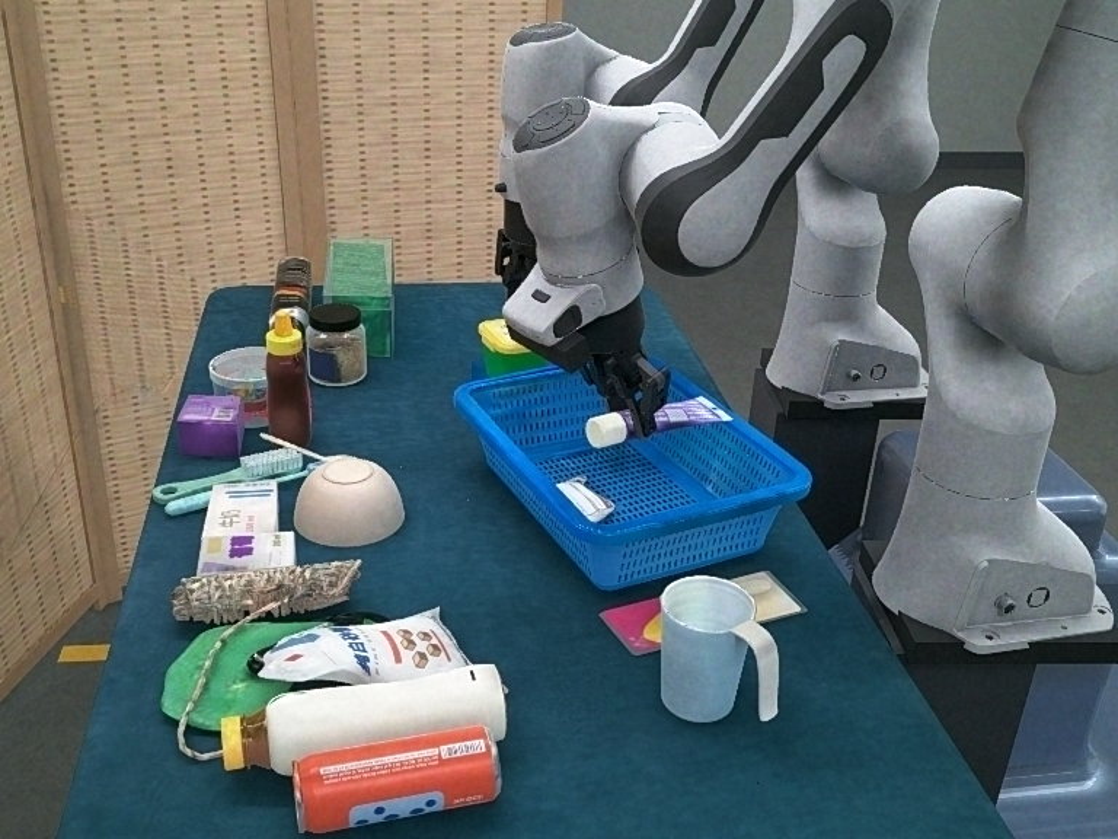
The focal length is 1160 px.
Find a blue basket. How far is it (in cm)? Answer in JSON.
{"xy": [619, 545], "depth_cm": 107.7}
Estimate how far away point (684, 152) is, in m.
0.922
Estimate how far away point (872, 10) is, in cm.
86.7
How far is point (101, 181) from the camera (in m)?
1.972
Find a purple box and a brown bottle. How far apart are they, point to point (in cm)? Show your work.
Purple box: at (217, 431), depth ≈ 134.7 cm
Brown bottle: at (290, 385), depth ≈ 134.5 cm
Gap in the image plane ≈ 10.0 cm
Depth gap = 134.7 − 134.5 = 0.2 cm
Straight-line distance = √(gap in the image plane² + depth gap²) = √(10.0² + 0.2²) = 10.0 cm
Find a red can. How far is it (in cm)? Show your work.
Pixel: (373, 781)
Edge pixels: (295, 796), (499, 761)
Span in the image = √((499 − 295)² + (796 − 761)²) = 207 px
True span ≈ 15.0 cm
Depth = focal length × true span ÷ span in the image = 1160 × 15.0 ÷ 207 = 84.1 cm
